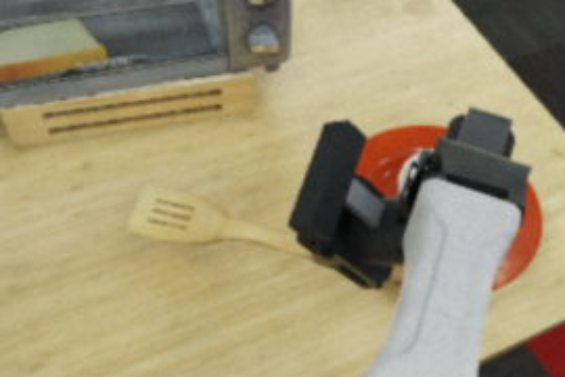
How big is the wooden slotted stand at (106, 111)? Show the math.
Real size: about 29.7 cm
Opposite edges: (6, 127), (255, 89)
Size in pixels = sqrt((255 - 6)^2 + (127 - 89)^2) = 252 px
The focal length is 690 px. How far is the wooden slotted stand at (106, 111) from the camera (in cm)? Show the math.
Distance from the camera = focal length * real size / size in pixels = 690 * 29.7 / 252 = 81.3 cm
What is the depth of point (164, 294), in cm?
76.2
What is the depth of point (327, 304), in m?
0.779
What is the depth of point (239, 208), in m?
0.833
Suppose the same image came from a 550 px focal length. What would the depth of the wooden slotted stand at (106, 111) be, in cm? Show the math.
Distance from the camera = focal length * real size / size in pixels = 550 * 29.7 / 252 = 64.8 cm
